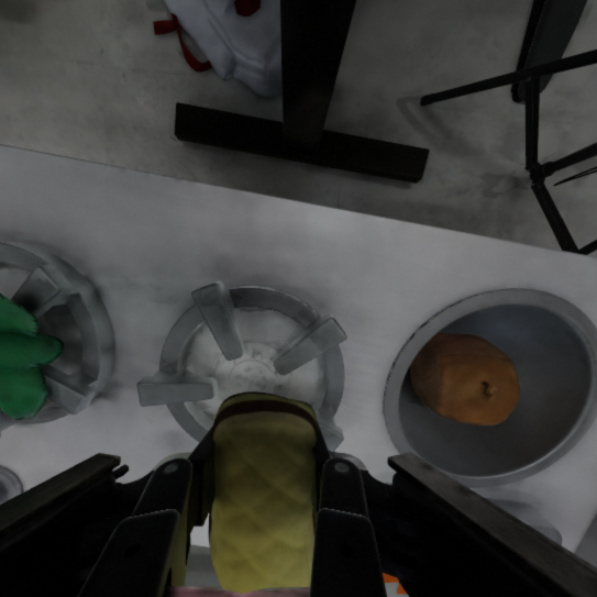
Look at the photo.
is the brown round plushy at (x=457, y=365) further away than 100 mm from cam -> yes
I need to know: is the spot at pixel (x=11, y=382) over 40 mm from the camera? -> yes
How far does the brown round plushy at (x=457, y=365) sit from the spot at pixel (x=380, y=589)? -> 181 mm
